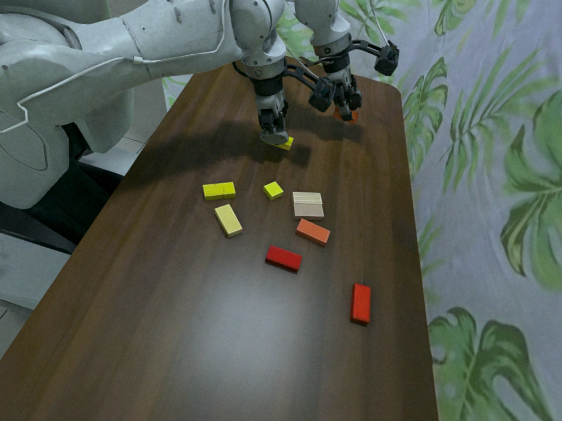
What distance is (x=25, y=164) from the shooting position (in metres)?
0.61

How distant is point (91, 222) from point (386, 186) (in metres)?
0.91

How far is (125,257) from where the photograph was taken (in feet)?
1.58

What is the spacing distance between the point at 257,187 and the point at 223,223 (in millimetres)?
120

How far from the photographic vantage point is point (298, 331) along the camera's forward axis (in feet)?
1.52

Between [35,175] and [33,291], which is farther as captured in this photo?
[33,291]

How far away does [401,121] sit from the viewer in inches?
33.20

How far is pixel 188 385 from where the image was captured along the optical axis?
39.8cm

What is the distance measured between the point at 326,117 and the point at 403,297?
49.5 cm

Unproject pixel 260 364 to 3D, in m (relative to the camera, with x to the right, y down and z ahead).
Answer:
(-0.030, 0.224, 0.427)

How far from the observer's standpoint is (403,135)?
80.8 cm

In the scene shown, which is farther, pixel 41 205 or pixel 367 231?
pixel 41 205

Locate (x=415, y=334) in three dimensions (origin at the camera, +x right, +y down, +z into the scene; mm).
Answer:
(225, 208, 494)

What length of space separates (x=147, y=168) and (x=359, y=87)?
66.6 cm

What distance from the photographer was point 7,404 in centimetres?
35.5

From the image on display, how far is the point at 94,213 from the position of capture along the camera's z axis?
0.97 m

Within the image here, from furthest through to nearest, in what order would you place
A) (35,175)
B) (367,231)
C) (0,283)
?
(0,283), (35,175), (367,231)
